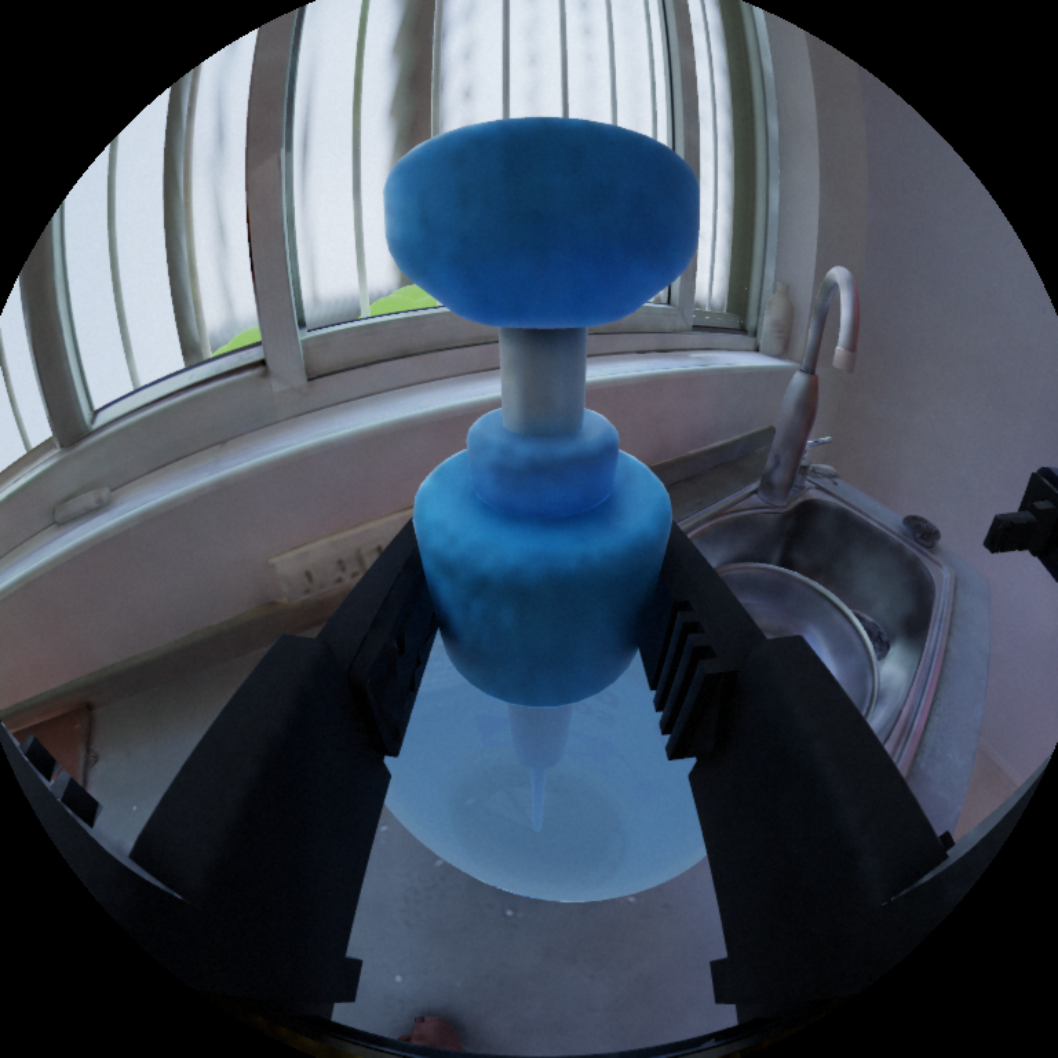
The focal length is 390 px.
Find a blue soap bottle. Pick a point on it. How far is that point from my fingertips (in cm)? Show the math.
Where the fingertips would meet: at (541, 557), depth ~ 7.0 cm
Blue soap bottle: at (526, 679), depth ~ 4.9 cm
Forward = object depth - fingertip depth = 4.9 - 7.0 = -2.1 cm
Right of the fingertips ~ -0.3 cm
Down from the fingertips ~ 1.5 cm
Total distance = sqrt(forward**2 + right**2 + down**2) = sqrt((-2.1)**2 + (-0.3)**2 + 1.5**2) = 2.6 cm
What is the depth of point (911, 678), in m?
0.27
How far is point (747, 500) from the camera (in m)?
0.56
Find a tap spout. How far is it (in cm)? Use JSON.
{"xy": [850, 298], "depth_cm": 25.6}
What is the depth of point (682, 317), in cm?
60.9
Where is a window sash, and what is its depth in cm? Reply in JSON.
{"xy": [426, 334], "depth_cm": 40.9}
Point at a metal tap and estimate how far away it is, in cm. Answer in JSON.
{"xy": [795, 434], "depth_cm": 47.5}
